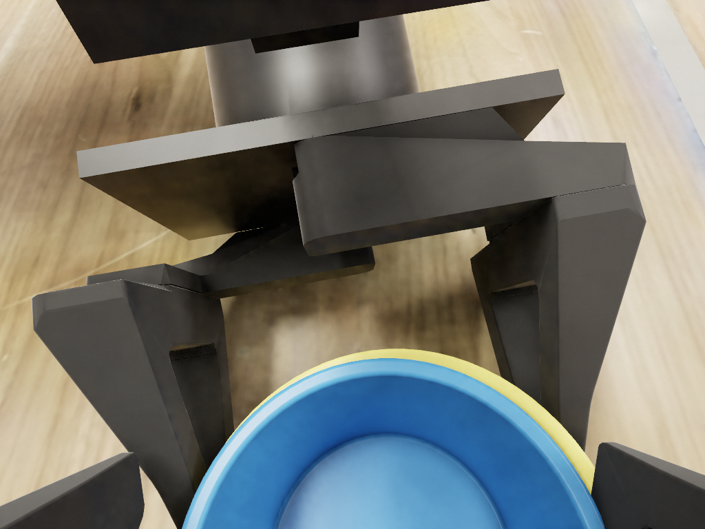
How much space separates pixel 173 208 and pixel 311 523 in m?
0.093

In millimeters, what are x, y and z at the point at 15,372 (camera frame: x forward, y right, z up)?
(164, -119, -38)

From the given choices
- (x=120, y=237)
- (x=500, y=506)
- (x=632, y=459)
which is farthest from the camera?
(x=120, y=237)

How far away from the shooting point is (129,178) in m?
0.099

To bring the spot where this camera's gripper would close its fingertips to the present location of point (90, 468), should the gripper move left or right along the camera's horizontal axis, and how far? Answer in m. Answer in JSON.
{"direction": "left", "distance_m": 0.047}

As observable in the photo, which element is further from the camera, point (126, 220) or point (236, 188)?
point (126, 220)

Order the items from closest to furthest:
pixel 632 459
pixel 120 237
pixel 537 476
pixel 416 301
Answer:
pixel 632 459
pixel 537 476
pixel 416 301
pixel 120 237

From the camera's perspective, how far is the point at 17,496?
0.473ft

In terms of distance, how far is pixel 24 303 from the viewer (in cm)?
17.8

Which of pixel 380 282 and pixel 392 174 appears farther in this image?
pixel 380 282

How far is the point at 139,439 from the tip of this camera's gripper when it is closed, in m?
0.046

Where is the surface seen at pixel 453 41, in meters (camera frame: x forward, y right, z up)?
(0.242, 0.053, 0.116)

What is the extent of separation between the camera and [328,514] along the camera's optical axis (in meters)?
0.128

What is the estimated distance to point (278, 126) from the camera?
0.096m

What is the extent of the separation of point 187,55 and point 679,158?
0.793ft

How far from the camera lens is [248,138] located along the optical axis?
0.315ft

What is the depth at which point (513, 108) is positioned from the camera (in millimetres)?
100

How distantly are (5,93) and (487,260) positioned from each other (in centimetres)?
25.8

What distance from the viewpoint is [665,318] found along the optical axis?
161 millimetres

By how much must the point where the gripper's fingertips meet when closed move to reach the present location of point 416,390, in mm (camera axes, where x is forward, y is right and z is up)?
(17, 12, 12)

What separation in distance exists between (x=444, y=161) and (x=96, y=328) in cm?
7.7

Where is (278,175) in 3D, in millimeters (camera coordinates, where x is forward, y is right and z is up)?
(114, -18, 22)

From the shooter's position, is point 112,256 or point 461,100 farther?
point 112,256

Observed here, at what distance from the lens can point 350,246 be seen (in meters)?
0.109

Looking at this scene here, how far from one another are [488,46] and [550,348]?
0.622 feet

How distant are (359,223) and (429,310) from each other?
0.269 ft

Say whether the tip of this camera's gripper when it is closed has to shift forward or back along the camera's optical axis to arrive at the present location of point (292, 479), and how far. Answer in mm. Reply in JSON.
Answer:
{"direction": "forward", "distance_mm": 39}
